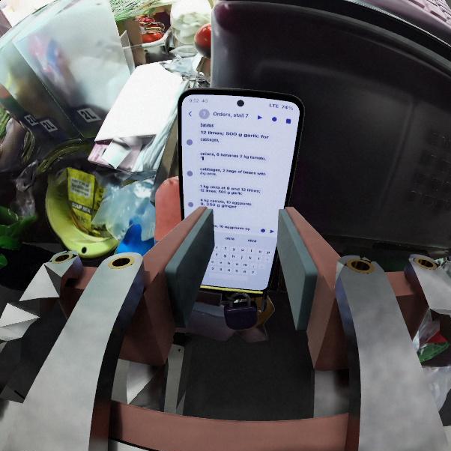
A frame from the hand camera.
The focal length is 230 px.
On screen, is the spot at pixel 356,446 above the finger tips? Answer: no
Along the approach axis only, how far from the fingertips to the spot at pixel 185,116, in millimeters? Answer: 33 mm
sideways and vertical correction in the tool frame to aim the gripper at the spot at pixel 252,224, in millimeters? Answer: right by 4 mm, down by 14 mm
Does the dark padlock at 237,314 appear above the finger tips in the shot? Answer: no
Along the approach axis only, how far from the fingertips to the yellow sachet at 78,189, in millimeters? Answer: 257 mm
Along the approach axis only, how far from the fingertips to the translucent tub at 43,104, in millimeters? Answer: 180 mm
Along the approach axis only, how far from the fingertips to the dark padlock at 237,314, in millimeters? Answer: 67 mm
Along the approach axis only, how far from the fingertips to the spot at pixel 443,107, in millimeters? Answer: 29 mm
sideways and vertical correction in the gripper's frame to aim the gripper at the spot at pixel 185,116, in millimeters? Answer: left by 36 mm, up by 58 mm
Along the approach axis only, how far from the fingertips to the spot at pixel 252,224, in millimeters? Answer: 51 mm
